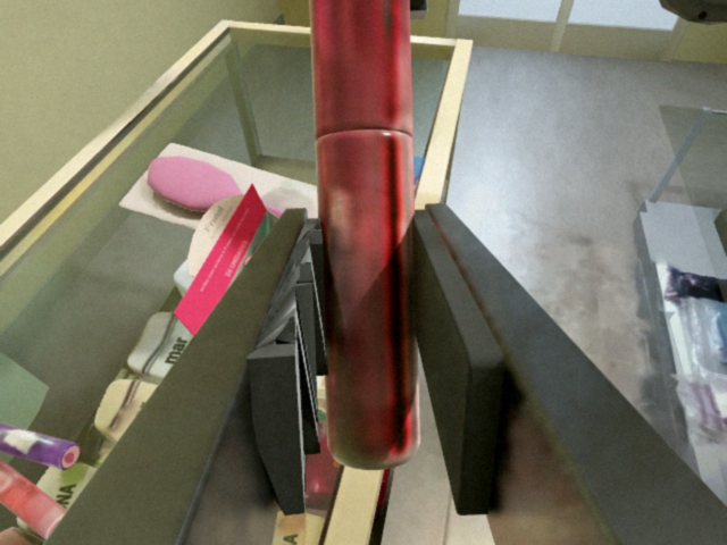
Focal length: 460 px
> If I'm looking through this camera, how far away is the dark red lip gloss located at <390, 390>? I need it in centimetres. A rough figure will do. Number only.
7
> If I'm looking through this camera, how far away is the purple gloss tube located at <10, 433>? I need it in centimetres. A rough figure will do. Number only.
30
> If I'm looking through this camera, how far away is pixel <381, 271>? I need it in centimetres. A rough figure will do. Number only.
7
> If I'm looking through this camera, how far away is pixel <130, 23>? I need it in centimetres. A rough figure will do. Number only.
165
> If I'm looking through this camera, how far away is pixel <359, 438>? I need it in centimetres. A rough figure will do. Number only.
8
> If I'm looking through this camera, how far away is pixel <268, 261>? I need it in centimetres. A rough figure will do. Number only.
6
